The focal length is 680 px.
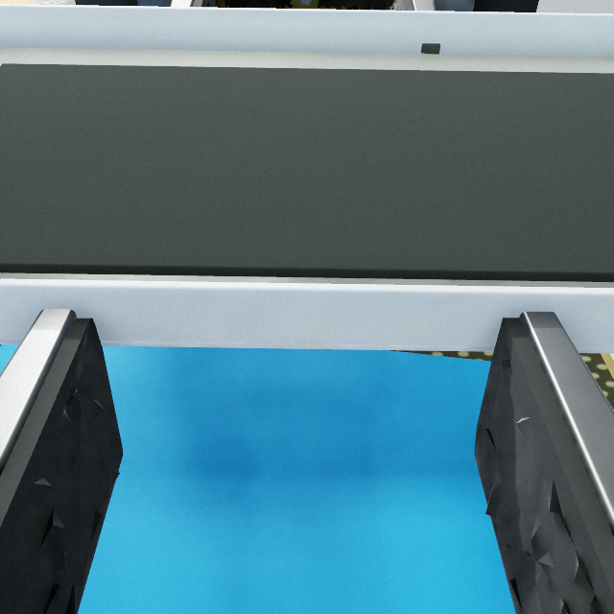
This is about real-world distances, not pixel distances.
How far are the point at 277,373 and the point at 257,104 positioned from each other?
11.6 cm

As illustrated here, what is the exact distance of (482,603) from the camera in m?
0.168

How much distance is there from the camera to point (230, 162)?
112mm

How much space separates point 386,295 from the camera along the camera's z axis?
7.9cm

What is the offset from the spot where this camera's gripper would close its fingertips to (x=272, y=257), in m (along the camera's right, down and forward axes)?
(-0.004, -0.017, 0.006)

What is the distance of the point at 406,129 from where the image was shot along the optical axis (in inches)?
4.78

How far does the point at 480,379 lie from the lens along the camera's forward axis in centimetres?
22.6

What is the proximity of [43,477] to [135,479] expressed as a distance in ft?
0.445

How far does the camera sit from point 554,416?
6.7 cm

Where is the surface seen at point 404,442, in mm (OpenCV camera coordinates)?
(29, 41, 206)

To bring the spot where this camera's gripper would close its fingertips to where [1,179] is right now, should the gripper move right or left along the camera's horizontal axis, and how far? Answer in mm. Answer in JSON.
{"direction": "left", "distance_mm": 47}

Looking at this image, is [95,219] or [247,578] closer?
[95,219]

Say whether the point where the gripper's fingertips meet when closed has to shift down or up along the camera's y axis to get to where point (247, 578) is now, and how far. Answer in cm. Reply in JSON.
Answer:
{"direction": "down", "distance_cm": 5.8}

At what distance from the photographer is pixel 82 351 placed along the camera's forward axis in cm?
7.7

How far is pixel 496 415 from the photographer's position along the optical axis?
82mm

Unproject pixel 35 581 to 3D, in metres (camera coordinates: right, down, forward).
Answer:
(-0.025, 0.025, 0.063)

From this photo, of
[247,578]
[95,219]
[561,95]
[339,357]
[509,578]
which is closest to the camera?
[509,578]

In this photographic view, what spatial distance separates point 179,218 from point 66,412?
0.038 m

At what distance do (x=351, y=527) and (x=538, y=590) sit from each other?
122 mm

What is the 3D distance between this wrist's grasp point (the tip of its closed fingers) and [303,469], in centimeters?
11.6

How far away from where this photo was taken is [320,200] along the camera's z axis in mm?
105

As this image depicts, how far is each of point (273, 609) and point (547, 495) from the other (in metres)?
0.120

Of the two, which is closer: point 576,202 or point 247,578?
point 576,202

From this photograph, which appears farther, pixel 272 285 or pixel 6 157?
pixel 6 157

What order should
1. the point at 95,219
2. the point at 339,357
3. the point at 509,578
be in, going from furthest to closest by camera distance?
the point at 339,357 > the point at 95,219 > the point at 509,578

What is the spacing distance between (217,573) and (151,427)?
0.054m

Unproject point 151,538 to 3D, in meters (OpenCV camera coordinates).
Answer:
(-0.041, 0.061, 0.181)
